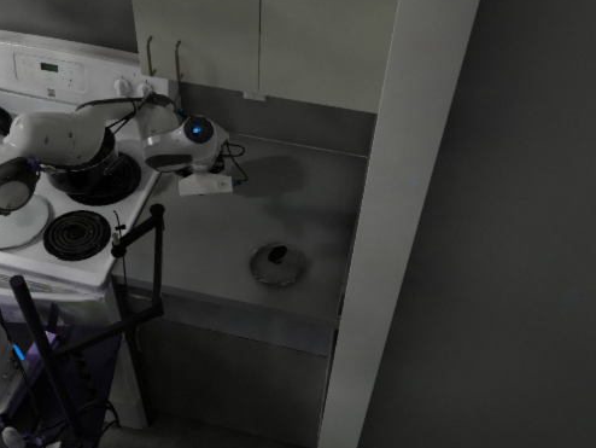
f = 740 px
Tell me the distance from the camera to the surface at column 565, row 440. Reply in plain English.

That's 2.26 m.

I'd like the distance from the camera to the black cooking pot at column 92, row 184. Reply in plain English.

Roughly 2.14 m.

Which sits in front relative to the camera, the surface at column 337, row 36 or the surface at column 589, row 432? Reply in plain English.

Pretty sure it's the surface at column 337, row 36.

Could you work out the distance between the surface at column 589, row 432 and the black cooking pot at column 92, row 184? Reply in plain English.

I'd say 1.63 m.

Work out how far the small glass lid at column 268, row 271 is from the camera's viewpoint. Reply in plain English.

It's about 2.00 m away.

Estimate the distance from the camera to the surface at column 64, row 323. Reply in plain English.

Estimated at 2.12 m.

